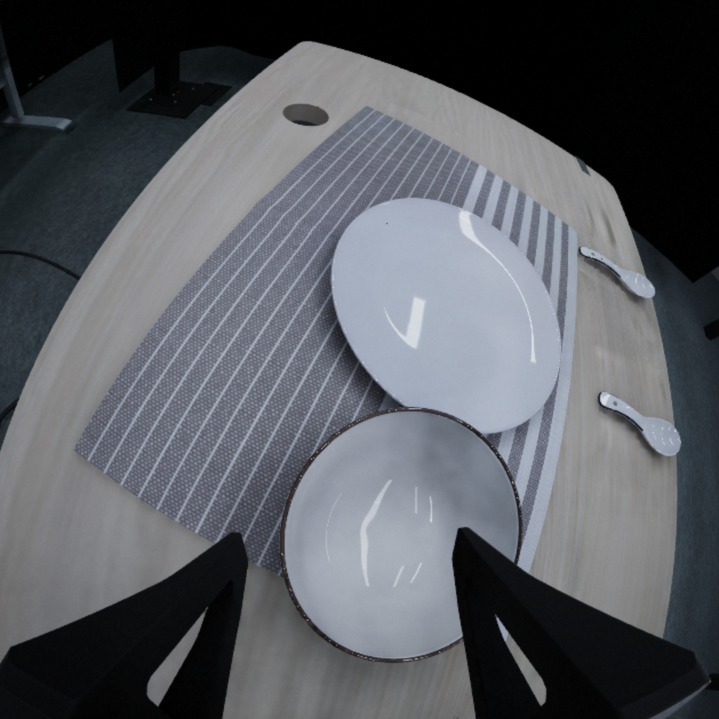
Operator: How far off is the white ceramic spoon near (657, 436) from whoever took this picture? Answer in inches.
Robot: 12
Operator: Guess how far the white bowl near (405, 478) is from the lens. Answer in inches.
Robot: 8
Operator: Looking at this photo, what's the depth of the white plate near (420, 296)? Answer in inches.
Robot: 10
